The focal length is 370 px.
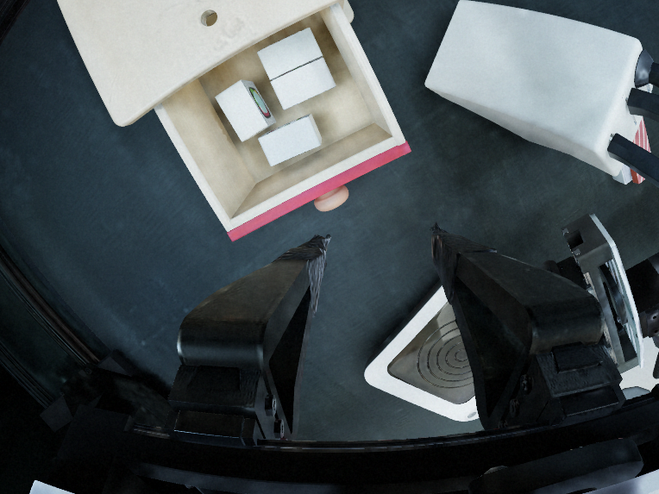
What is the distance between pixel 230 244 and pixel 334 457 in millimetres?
276

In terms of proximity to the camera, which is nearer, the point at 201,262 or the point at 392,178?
the point at 392,178

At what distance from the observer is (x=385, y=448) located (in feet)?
0.21

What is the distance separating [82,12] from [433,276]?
1.105 feet

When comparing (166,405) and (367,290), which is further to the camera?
(166,405)

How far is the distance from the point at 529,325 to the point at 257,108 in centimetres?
20.7

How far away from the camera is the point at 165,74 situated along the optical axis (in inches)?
6.40

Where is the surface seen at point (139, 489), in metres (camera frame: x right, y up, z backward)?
(-0.043, -0.054, -0.063)

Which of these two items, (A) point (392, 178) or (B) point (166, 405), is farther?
(B) point (166, 405)

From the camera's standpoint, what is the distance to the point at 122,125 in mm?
173

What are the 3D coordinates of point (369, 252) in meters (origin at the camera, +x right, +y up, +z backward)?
(0.035, -0.005, -0.322)

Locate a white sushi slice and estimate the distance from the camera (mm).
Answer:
[307, 77], 217 mm

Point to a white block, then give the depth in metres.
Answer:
(509, 81), 0.190 metres

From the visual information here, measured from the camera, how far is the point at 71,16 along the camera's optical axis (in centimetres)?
14.5

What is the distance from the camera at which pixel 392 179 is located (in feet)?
0.97

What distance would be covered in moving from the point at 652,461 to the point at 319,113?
27.0 cm

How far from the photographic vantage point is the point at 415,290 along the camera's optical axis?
33.8cm

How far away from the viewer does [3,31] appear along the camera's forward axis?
222 millimetres

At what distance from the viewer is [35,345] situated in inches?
14.98
